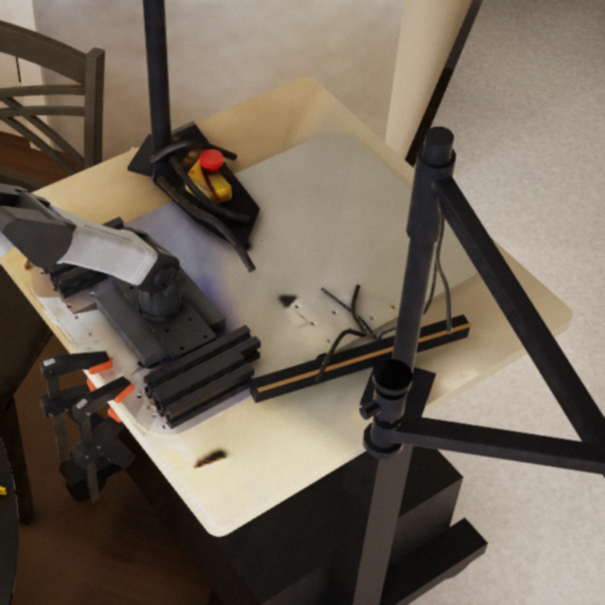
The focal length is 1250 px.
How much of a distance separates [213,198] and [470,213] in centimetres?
68.3

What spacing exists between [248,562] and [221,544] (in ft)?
0.197

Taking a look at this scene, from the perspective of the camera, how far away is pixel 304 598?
7.393 ft

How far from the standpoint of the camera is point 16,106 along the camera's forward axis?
91.03 inches

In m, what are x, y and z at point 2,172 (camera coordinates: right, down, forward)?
(-0.582, -0.252, 2.427)

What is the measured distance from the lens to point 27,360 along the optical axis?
7.374 feet

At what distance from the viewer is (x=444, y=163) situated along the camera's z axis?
1.450 m

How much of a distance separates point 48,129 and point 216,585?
90.3 cm

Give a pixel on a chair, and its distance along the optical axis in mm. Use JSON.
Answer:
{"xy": [51, 59], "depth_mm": 2213}

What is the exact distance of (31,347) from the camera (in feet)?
7.414

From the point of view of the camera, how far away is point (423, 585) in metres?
2.388

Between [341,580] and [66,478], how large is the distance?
649 millimetres

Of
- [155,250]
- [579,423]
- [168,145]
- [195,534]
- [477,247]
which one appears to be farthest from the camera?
[195,534]

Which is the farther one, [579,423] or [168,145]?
[168,145]

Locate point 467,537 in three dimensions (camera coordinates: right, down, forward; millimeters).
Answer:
(325, 463, 2462)

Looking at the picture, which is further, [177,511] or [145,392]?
[177,511]

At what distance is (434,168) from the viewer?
1446mm

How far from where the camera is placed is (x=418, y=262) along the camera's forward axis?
62.26 inches
